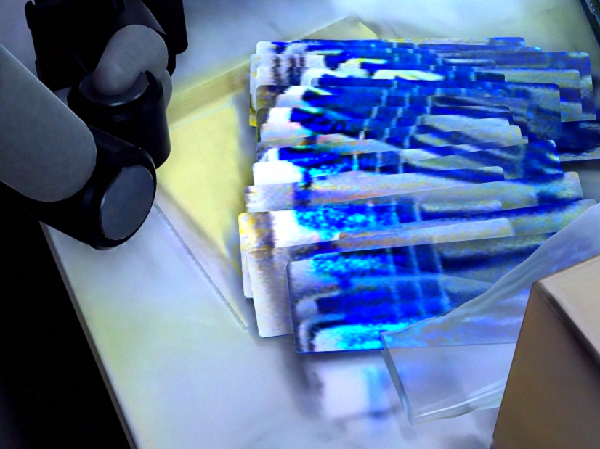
- From where the camera sits, does the point at (x=588, y=39) lie nearer than the point at (x=110, y=418)? Format: JSON
- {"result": true}
- Check whether the distance from the camera to the point at (x=33, y=341) exceeds 1.2 m. Format: JSON
- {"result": true}
- Not the pixel distance, the real one: how far is the point at (x=588, y=39) from the point at (x=221, y=95) in m? Format: JSON
- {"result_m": 0.26}
- Quick one: depth of the point at (x=150, y=133) in m? Format: JSON
- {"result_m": 1.05}
- What depth would a depth sensor at the camera report for the point at (x=557, y=87) in m? Format: JSON
- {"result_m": 1.16}
